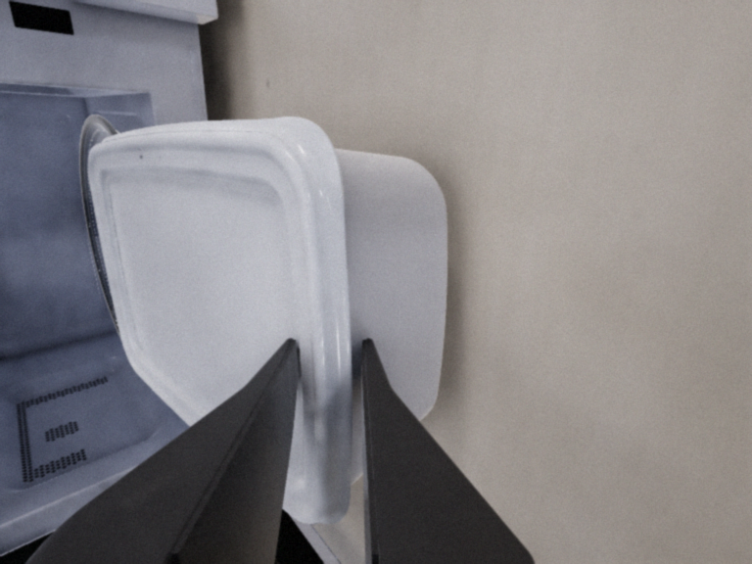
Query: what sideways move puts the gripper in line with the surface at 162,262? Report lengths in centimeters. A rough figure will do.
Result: 8 cm left
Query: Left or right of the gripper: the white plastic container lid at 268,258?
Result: Left
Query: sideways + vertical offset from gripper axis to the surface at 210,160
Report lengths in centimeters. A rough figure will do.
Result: 4 cm left, 6 cm up
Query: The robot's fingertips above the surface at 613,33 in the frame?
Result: No
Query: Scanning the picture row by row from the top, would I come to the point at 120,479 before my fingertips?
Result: No
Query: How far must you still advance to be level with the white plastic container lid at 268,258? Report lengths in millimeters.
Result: Approximately 7 mm
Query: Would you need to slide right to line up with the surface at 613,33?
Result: Yes
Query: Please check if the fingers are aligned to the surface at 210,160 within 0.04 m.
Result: No
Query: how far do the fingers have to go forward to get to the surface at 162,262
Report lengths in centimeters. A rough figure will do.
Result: Approximately 6 cm
